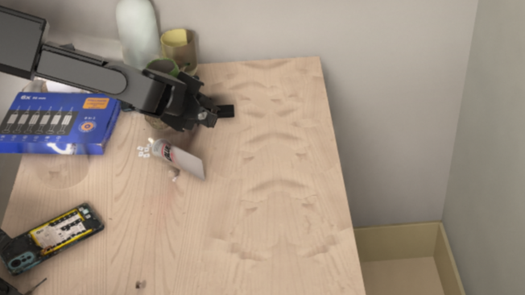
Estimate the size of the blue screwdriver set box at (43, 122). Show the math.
Actual span ≈ 22.1 cm
Edges: (1, 122), (115, 124)
Span in pixels = sqrt((115 - 1)^2 + (124 - 122)^2) = 114 px
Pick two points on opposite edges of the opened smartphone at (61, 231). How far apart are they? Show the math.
Actual span ≈ 16.3 cm
Edges: (4, 262), (95, 214)
Span in pixels = sqrt((95 - 4)^2 + (262 - 214)^2) = 103 px
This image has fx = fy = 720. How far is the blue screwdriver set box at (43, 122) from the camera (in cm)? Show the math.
Depth = focal length * actual span / span in pixels = 720 * 22.1 / 114 = 139.6 cm
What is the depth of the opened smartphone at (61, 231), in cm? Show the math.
Depth = focal length * actual span / span in pixels = 720 * 16.3 / 103 = 113.9 cm
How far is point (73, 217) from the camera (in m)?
1.23
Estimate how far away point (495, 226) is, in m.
1.54
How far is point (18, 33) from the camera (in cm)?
118.2
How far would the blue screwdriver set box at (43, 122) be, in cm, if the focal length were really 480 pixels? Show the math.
Depth = focal length * actual span / span in pixels = 480 * 22.1 / 114 = 93.1 cm
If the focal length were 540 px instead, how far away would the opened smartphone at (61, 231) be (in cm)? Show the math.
Depth = focal length * actual span / span in pixels = 540 * 16.3 / 103 = 85.5 cm
